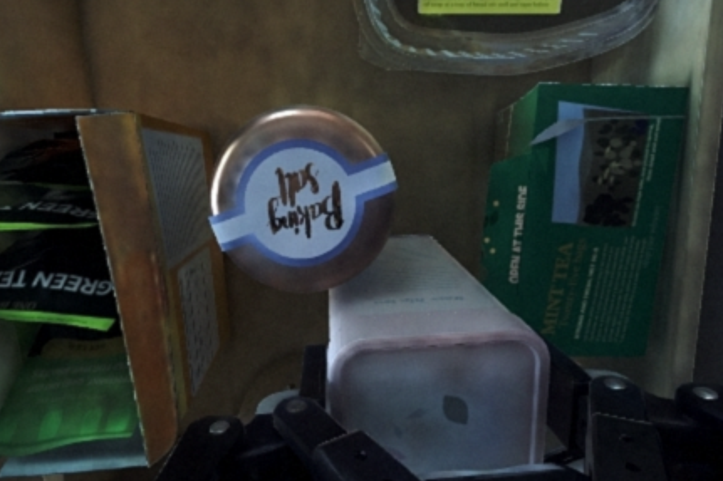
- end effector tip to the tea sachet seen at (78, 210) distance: 14.1 centimetres
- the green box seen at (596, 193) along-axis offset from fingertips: 4.5 centimetres
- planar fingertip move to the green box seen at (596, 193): 8.9 centimetres to the right / 5.5 centimetres up
